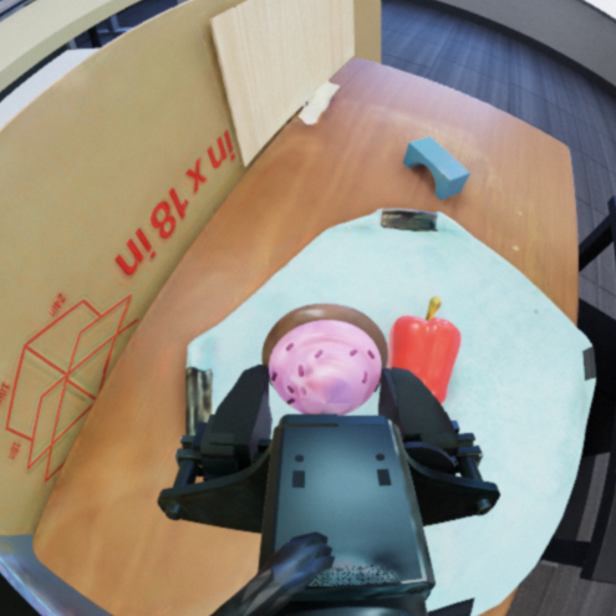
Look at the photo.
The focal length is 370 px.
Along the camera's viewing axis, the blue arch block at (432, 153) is 32 centimeters out.
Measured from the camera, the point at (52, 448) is 20 centimeters away.
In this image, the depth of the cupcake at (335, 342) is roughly 13 centimeters.
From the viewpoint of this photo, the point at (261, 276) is 28 centimeters away.
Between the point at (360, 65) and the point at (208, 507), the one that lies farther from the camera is the point at (360, 65).
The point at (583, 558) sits 23 centimeters from the camera.
